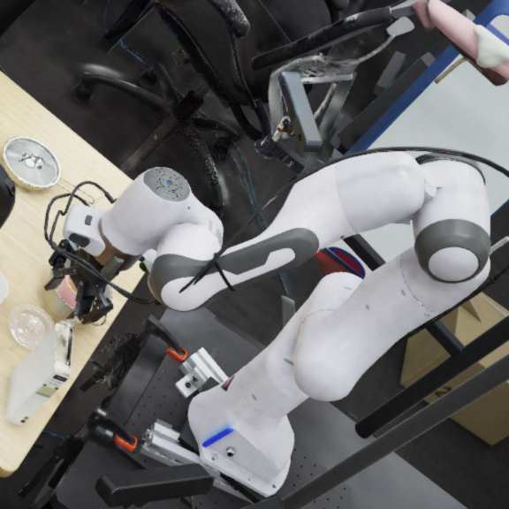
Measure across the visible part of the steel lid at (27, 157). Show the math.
Physical size ~ 12.1 cm
Endpoints: (9, 139), (54, 184)
Size in pixels = sqrt((54 - 9)**2 + (184 - 139)**2) = 64 px
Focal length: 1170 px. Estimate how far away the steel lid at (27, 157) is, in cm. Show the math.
Depth = focal length * physical size / size in pixels = 1170 * 12.1 / 64 = 221.2 cm
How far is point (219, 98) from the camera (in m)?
3.275
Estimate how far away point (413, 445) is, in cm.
359.4
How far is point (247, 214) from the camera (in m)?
3.791
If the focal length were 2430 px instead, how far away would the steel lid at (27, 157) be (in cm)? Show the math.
Depth = focal length * physical size / size in pixels = 2430 * 12.1 / 64 = 459.4 cm
